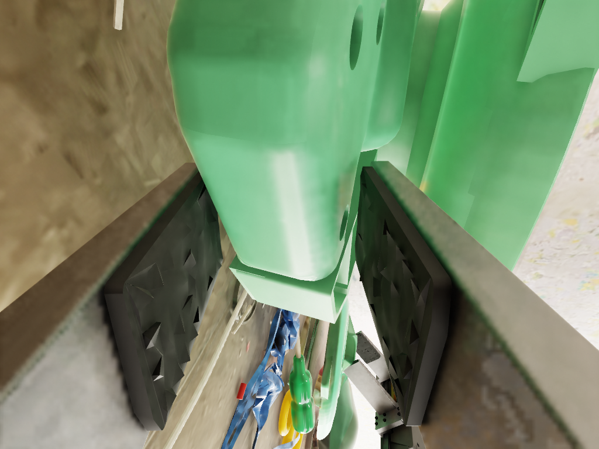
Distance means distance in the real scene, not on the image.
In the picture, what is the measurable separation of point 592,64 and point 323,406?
1.262ft

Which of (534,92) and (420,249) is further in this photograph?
(534,92)

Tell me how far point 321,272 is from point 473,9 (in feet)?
0.24

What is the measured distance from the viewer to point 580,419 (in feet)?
0.07

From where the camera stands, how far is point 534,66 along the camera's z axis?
0.07 meters

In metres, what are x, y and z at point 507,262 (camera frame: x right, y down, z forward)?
(0.051, 0.009, 0.085)

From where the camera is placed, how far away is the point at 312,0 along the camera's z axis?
0.139ft

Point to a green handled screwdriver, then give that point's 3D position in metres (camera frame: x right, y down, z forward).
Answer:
(299, 373), at (0.000, 0.131, 0.307)

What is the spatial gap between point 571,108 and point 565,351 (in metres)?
0.06

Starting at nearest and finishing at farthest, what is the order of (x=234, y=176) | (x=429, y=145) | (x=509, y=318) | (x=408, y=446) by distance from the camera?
(x=509, y=318), (x=234, y=176), (x=429, y=145), (x=408, y=446)

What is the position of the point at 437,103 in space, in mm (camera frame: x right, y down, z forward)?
(45, -39, 112)

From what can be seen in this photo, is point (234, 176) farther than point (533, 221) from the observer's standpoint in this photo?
No

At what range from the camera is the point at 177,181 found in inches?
2.51

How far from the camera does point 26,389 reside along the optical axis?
1.02 inches

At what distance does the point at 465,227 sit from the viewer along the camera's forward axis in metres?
0.09

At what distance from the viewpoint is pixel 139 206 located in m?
0.05

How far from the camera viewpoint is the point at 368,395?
42.5 centimetres

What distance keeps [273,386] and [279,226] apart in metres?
0.20

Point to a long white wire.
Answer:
(183, 416)
